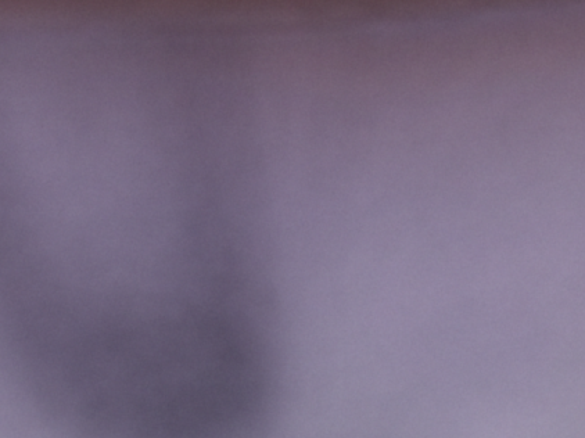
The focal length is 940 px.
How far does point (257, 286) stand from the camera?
4.08 inches

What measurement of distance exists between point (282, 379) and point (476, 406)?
0.023 m

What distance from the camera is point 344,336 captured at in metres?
0.106

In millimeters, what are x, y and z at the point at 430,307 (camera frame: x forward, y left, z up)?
(105, -15, -10)

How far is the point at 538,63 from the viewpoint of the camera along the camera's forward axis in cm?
9.5

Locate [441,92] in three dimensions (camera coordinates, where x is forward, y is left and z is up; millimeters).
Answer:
(96, -15, 13)

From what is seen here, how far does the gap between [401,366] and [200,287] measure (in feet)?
0.081

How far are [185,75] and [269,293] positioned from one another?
0.026m

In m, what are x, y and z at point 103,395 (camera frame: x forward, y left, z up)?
(0.109, 0.022, -0.021)

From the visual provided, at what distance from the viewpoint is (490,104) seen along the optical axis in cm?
9.6

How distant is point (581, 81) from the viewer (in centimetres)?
9.6

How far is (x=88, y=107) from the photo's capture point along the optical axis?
0.096 meters

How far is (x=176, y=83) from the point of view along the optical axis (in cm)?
9.5

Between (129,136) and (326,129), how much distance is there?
0.066 ft

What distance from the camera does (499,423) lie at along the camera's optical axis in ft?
0.361

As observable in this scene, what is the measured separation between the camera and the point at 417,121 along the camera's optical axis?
9.7 cm

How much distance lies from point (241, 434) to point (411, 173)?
0.122 feet
